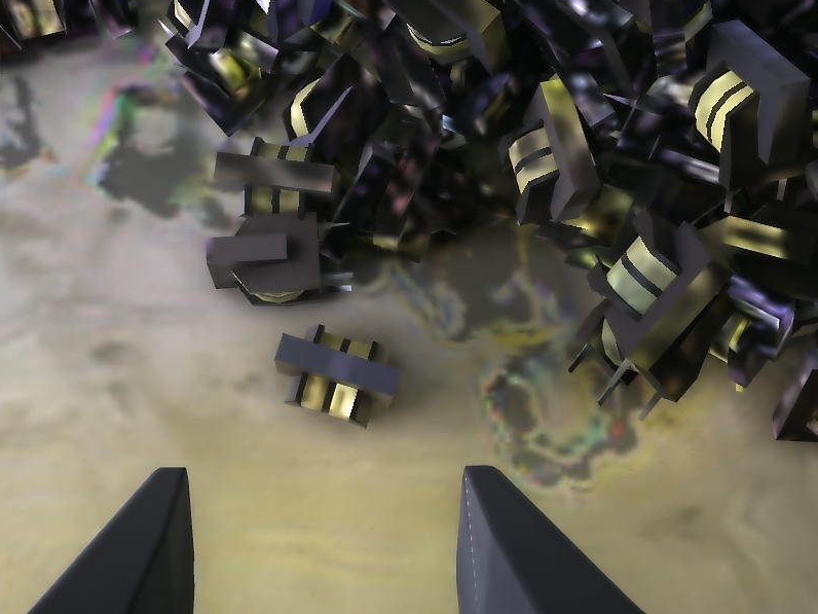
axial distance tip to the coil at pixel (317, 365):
3.2 cm
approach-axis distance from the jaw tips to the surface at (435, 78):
5.6 cm
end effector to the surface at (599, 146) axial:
5.8 cm
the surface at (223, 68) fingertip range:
7.4 cm
